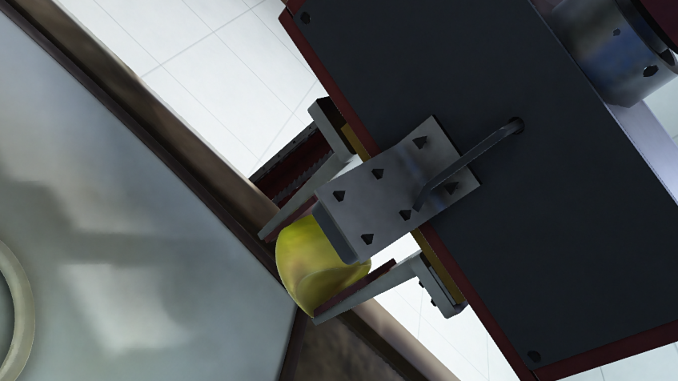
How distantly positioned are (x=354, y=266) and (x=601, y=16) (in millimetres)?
139

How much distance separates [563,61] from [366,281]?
0.117 metres

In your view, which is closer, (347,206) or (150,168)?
(347,206)

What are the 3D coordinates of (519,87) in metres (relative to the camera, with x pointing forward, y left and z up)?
(0.155, -0.052, 0.030)

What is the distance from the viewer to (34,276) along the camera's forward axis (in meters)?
0.193

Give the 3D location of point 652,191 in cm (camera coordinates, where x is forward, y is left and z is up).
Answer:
(14.1, -8.3, 0.0)

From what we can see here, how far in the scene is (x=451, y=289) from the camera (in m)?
0.193

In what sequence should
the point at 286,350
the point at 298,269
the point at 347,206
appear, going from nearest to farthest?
the point at 347,206 < the point at 298,269 < the point at 286,350

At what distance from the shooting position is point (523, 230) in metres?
0.166

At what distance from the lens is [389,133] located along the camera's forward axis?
0.611 feet

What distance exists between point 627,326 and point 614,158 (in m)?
0.050

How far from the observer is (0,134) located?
215mm

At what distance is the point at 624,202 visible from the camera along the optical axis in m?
0.146

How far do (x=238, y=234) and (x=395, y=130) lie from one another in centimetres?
12.7

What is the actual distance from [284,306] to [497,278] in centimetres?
13.2

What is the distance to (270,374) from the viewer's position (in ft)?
0.801

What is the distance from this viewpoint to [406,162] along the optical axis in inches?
7.15

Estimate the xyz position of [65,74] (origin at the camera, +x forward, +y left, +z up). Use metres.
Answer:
(0.258, 0.127, 0.054)

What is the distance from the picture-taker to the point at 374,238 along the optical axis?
6.64 inches

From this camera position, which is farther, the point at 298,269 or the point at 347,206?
the point at 298,269

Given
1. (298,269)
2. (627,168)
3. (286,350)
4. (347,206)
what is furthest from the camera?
(286,350)

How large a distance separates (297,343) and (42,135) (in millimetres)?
146

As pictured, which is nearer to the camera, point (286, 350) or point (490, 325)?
point (490, 325)
